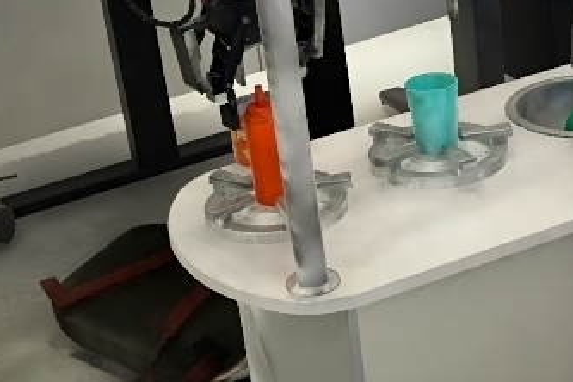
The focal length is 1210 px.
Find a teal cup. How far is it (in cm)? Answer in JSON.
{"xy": [434, 105], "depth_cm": 111.8}
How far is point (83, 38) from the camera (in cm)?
260.6
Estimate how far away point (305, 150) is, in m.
0.92
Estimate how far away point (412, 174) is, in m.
1.11
